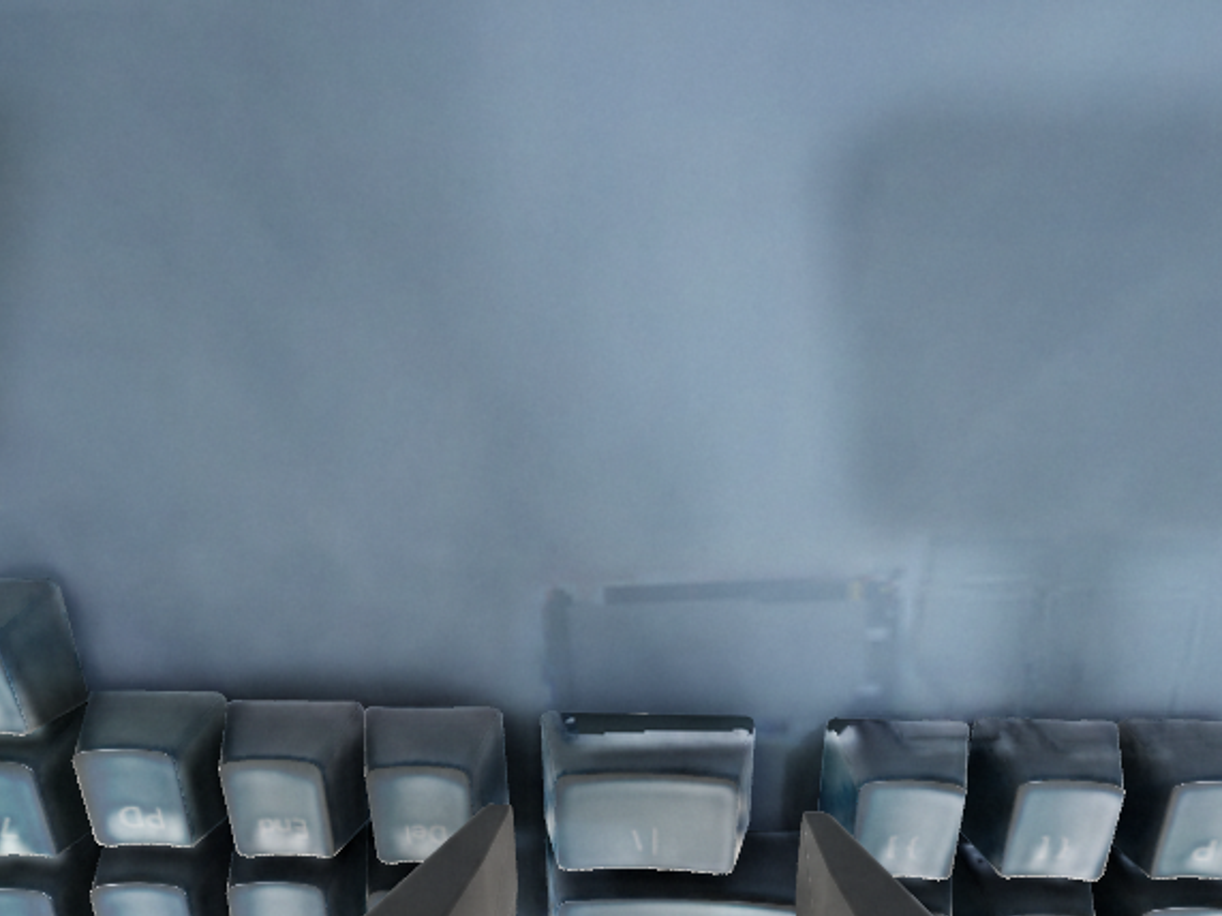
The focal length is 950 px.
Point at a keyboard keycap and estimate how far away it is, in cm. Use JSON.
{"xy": [593, 820], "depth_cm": 11.8}
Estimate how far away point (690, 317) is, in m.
0.104
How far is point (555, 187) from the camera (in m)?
0.099
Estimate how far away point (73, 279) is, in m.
0.104
